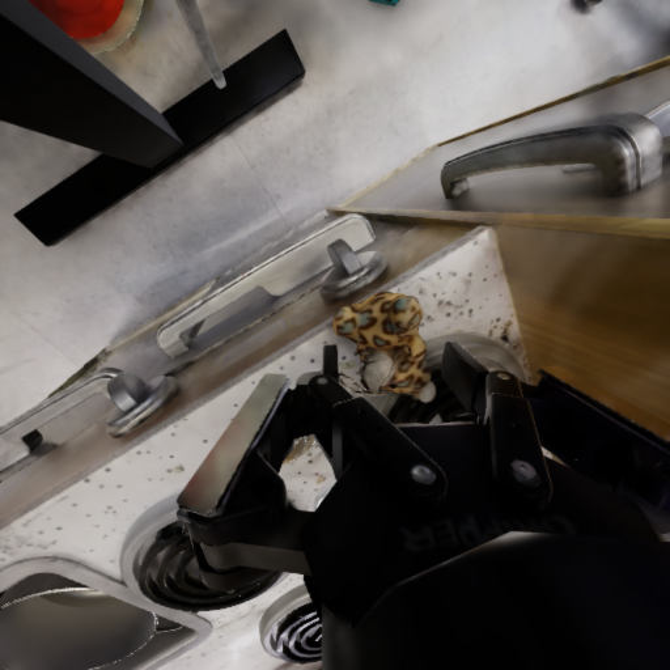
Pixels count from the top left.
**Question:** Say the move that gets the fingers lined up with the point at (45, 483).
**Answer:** left: 247 mm; down: 110 mm

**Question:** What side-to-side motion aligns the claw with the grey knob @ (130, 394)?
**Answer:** left: 176 mm

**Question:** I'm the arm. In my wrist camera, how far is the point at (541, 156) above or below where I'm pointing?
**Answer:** up: 107 mm

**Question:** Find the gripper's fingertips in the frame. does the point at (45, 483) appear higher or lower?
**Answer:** lower

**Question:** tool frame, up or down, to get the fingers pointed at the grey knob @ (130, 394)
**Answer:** down

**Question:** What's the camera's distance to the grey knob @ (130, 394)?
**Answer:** 206 mm

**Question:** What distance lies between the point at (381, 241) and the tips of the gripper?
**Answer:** 152 mm

